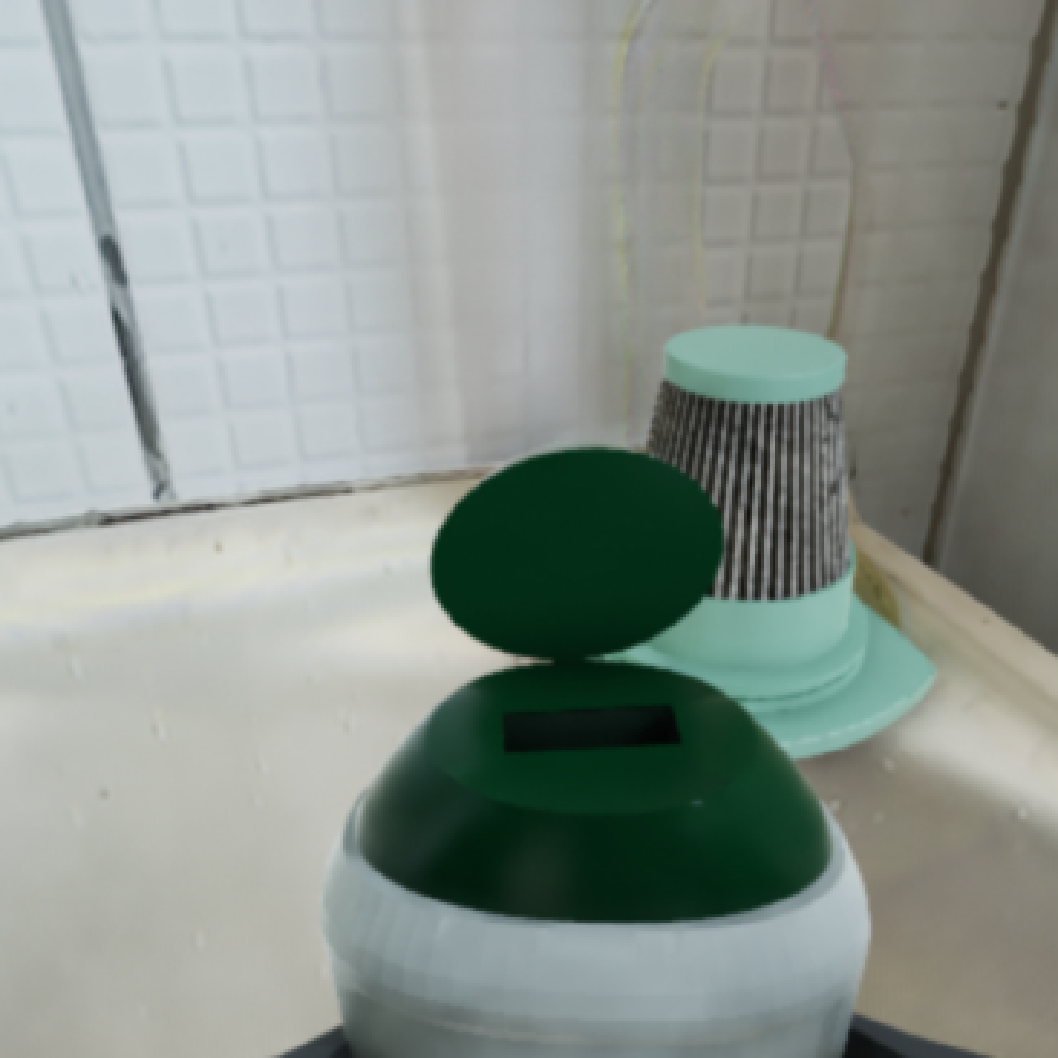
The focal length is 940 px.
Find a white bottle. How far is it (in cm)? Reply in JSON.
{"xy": [673, 932], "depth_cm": 11.0}
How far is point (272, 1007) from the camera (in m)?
0.331
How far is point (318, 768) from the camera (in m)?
0.319
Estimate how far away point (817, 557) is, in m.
0.252
